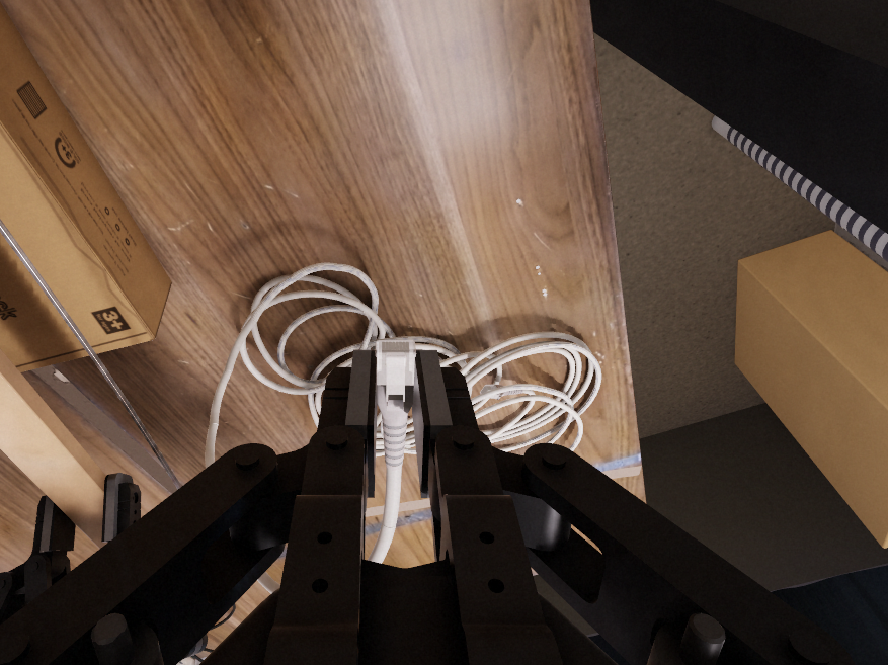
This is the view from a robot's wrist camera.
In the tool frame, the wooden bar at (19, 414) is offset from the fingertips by 18.1 centimeters left, 7.8 centimeters down and 9.3 centimeters forward.
